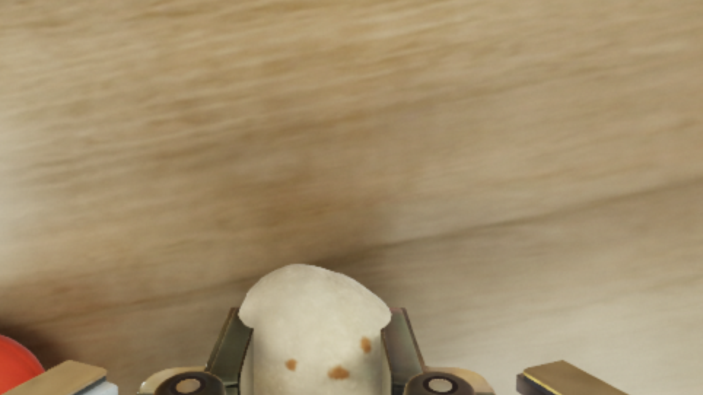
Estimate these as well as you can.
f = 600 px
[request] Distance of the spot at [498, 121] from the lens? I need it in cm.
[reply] 15
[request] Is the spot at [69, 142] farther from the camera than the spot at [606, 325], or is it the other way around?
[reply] spot at [606, 325]
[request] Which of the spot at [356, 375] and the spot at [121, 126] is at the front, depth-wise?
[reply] spot at [356, 375]
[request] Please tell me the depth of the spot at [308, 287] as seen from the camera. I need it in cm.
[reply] 13
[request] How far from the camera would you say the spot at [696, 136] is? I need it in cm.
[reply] 16
